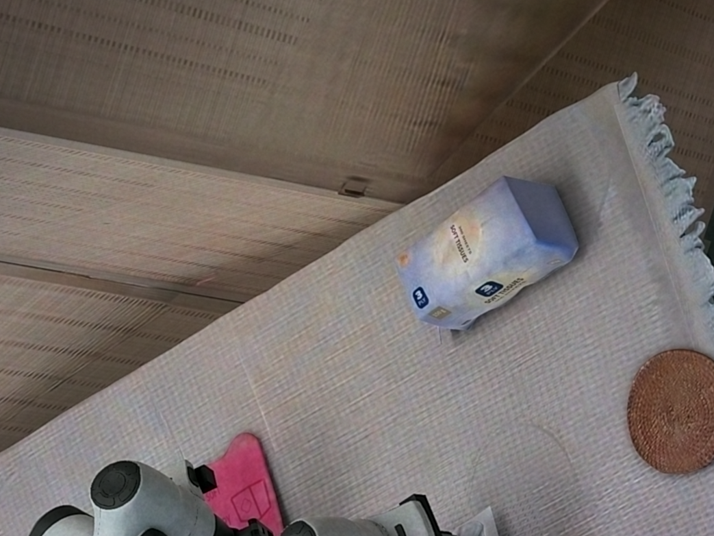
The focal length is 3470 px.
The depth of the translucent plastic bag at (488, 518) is 14.5 ft.
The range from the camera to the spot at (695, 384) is 14.0 ft.
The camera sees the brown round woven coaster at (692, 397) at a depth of 14.0 ft.
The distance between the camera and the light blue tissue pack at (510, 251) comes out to 14.3 ft.
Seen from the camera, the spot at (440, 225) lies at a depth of 14.5 ft.
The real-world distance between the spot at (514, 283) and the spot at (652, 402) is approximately 0.8 ft.
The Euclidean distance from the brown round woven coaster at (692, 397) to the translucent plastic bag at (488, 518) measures 1.1 ft.
